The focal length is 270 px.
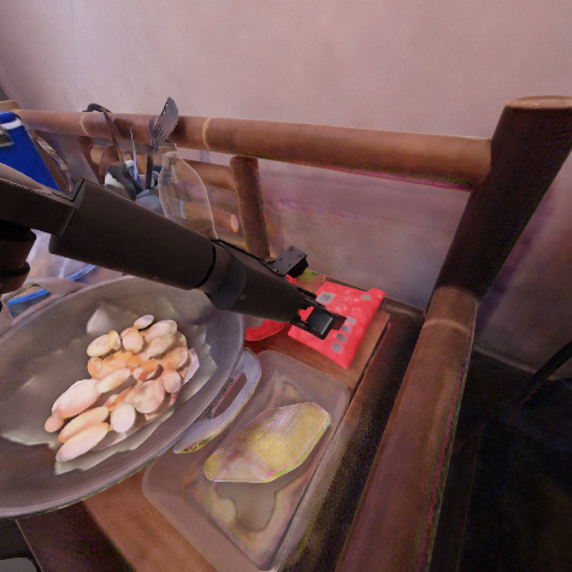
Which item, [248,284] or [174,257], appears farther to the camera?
[248,284]

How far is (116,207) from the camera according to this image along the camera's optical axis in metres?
0.161

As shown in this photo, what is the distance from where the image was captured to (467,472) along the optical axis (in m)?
0.438

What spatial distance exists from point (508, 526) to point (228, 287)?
460mm

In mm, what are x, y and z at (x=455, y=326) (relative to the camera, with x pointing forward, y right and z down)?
(298, 190, 45)

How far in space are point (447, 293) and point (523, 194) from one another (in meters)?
0.138

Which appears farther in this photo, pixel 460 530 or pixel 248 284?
pixel 460 530

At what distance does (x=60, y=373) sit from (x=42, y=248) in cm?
28.4

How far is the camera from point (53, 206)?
0.139 m

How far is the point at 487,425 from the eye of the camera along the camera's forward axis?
0.450 meters

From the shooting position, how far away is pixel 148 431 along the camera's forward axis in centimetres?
31.3

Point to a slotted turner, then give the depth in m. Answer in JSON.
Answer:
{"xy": [170, 115], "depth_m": 0.468}

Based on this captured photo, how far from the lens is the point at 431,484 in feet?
0.668

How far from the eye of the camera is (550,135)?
21.4 cm

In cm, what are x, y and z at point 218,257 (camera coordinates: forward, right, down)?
(22.1, -5.5, -2.4)

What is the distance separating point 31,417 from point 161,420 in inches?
5.91

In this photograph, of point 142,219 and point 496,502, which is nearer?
point 142,219

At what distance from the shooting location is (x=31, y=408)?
33.3 cm
